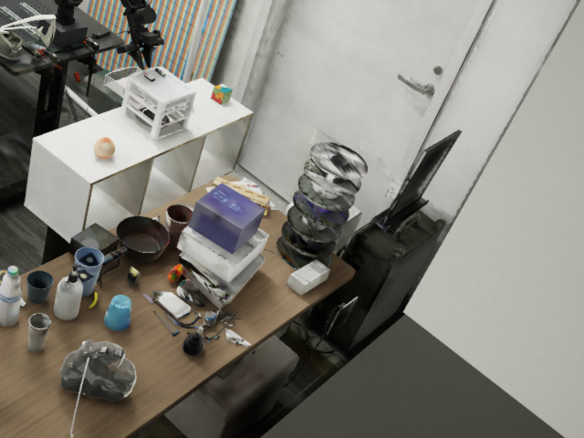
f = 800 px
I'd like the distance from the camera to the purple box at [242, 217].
~8.2 ft
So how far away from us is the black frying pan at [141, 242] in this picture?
~8.7 ft
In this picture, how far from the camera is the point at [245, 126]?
~11.1 ft
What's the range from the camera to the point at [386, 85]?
~12.0 ft
